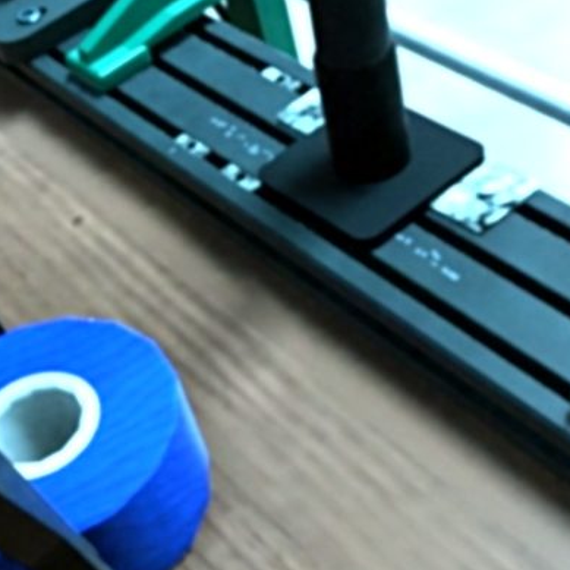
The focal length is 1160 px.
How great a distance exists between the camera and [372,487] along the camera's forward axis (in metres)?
0.29

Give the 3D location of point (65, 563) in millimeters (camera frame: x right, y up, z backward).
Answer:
(-43, -55, -224)

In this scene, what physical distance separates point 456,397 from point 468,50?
0.18m

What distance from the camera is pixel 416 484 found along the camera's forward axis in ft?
0.94

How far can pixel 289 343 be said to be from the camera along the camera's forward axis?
0.33 meters

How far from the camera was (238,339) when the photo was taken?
33.5 cm

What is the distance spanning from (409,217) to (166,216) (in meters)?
0.09

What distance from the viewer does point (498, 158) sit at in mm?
1517

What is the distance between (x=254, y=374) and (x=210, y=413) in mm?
17

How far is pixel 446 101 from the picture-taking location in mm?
1623

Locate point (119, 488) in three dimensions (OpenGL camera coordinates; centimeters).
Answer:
(-3.7, -4.6, -26.0)

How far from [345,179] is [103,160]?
0.360 ft

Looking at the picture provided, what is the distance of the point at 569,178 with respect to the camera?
1.47m

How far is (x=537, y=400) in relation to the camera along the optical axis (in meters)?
0.28

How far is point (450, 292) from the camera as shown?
305 mm

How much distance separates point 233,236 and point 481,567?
0.453 feet

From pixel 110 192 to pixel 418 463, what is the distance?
0.16 metres

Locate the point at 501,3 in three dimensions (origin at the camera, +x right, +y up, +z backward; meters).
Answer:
(0.315, 0.409, -1.762)
